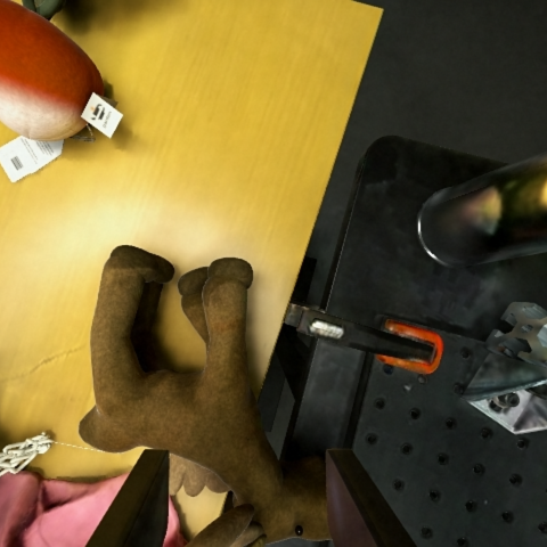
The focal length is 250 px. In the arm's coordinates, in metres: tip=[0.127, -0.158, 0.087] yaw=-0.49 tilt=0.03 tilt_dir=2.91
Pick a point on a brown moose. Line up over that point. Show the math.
Brown moose: at (153, 408)
Spot straight below the gripper: (249, 356)
Offset right in the image: about -0.053 m
Offset up in the image: about -0.013 m
Image right, in the arm's axes = (cos(yaw), sin(yaw)) = (cos(-0.49), sin(-0.49)) = (0.882, -0.471)
Image up, in the arm's axes = (-sin(yaw), cos(yaw)) = (0.471, 0.882)
Move = offset right * image right + offset up * image up = -0.053 * (0.882, -0.471) + (-0.013) * (0.471, 0.882) = (-0.053, 0.013) m
Goal = tip + move = (0.127, -0.158) + (-0.053, 0.013) = (0.074, -0.145) m
Distance to move = sqrt((-0.053)^2 + 0.013^2) = 0.055 m
Lined up already (within 0.02 m)? 0.055 >= 0.02, so no
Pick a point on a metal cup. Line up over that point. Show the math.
Metal cup: at (454, 235)
Spot straight below the gripper: (249, 356)
Offset right in the image: about 0.138 m
Offset up in the image: about 0.090 m
Image right, in the arm's axes = (cos(yaw), sin(yaw)) = (cos(-0.49), sin(-0.49)) = (0.882, -0.471)
Image up, in the arm's axes = (-sin(yaw), cos(yaw)) = (0.471, 0.882)
Move = offset right * image right + offset up * image up = 0.138 * (0.882, -0.471) + 0.090 * (0.471, 0.882) = (0.164, 0.014) m
Goal = tip + move = (0.127, -0.158) + (0.164, 0.014) = (0.291, -0.144) m
Distance to move = sqrt(0.164^2 + 0.014^2) = 0.165 m
Lined up already (within 0.02 m)? 0.165 >= 0.02, so no
